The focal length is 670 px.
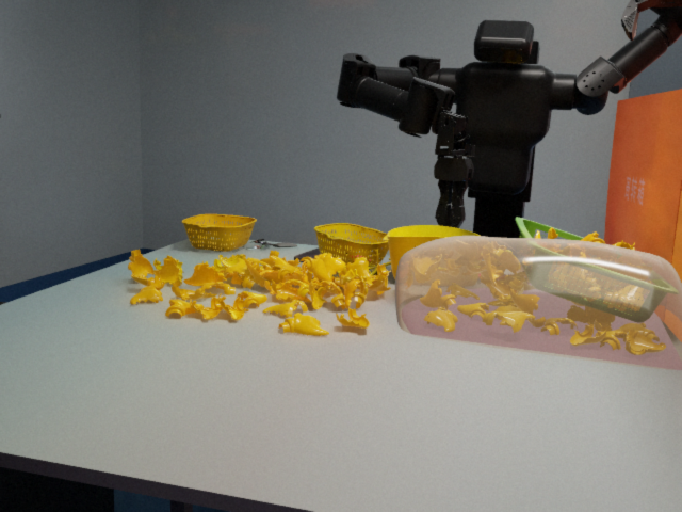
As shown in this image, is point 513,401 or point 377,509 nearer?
point 377,509

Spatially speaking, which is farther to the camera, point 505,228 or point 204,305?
point 505,228

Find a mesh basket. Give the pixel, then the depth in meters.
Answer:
(241, 234), 1.694 meters

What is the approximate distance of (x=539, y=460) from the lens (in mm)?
692

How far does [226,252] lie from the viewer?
1.693 m

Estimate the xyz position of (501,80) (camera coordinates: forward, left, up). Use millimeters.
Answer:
(1840, -442, 483)

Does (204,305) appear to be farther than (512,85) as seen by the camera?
No

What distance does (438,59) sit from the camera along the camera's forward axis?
1933 millimetres

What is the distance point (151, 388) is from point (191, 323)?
0.273 m

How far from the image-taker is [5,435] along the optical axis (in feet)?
2.291

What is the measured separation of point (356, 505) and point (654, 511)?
272 mm

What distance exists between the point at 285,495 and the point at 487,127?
4.846 ft

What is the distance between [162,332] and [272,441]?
40.6 cm

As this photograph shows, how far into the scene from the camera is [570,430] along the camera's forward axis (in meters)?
0.764

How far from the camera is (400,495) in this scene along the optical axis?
0.616 meters

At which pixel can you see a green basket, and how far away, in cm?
(526, 233), 123.7 cm

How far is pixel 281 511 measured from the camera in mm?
593

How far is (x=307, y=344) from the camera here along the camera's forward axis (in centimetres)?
102.3

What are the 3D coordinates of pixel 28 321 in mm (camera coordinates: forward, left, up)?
(1077, 504, -106)
